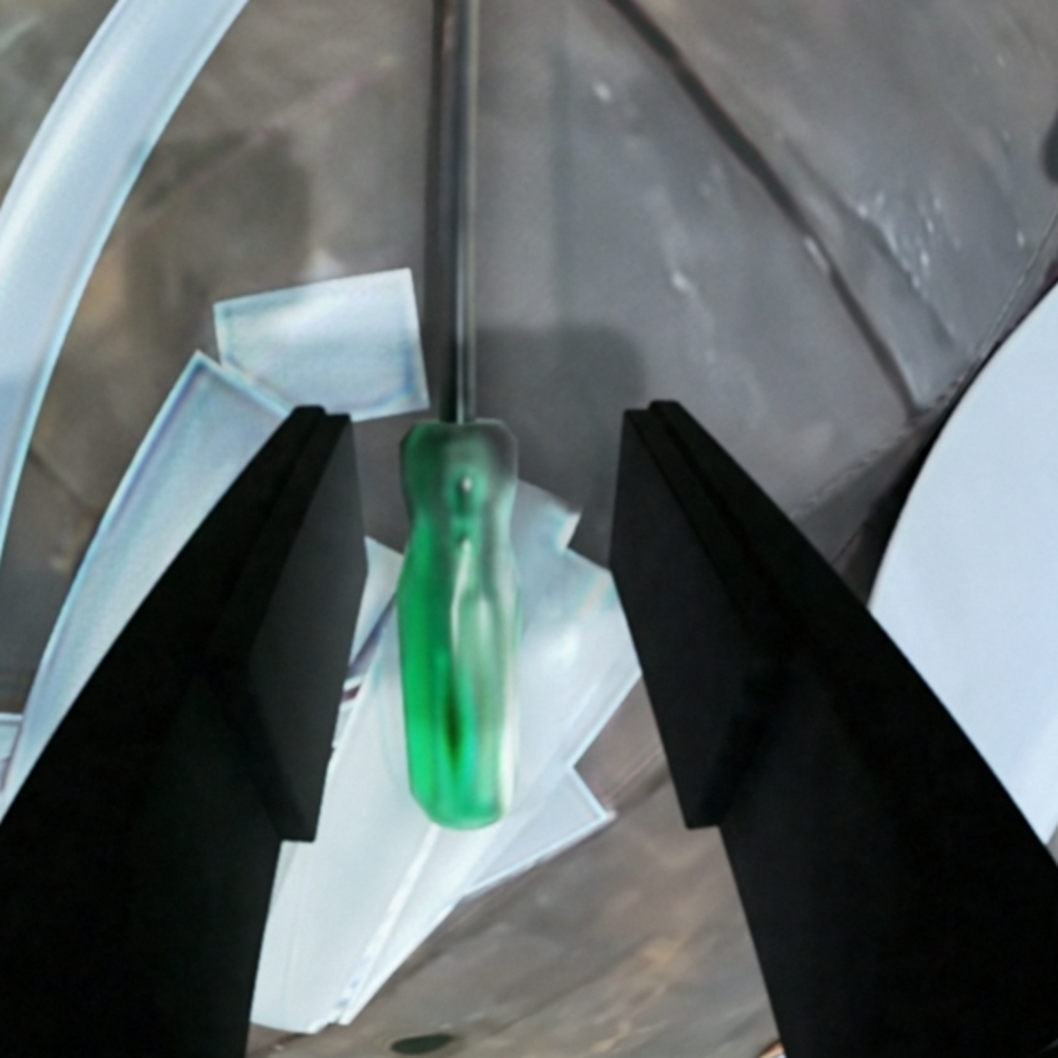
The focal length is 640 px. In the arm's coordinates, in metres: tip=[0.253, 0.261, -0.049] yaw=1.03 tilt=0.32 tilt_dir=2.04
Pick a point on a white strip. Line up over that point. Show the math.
White strip: pixel (89, 122)
Going straight down, the gripper lands at: (471, 472)
Error right in the picture ~ -0.062 m
Error up in the picture ~ 0.059 m
Picture right, in the arm's axes = (cos(yaw), sin(yaw)) = (cos(1.03), sin(1.03)) = (0.515, 0.857)
Picture up, in the arm's axes = (-sin(yaw), cos(yaw)) = (-0.857, 0.515)
Move = error right * picture right + error up * picture up = -0.062 * (0.515, 0.857) + 0.059 * (-0.857, 0.515) = (-0.082, -0.023) m
Goal = tip + move = (0.253, 0.261) + (-0.082, -0.023) = (0.171, 0.238) m
Length of the move = sqrt((-0.082)**2 + (-0.023)**2) = 0.085 m
Lined up to begin with (within 0.02 m)? 0.085 >= 0.02, so no
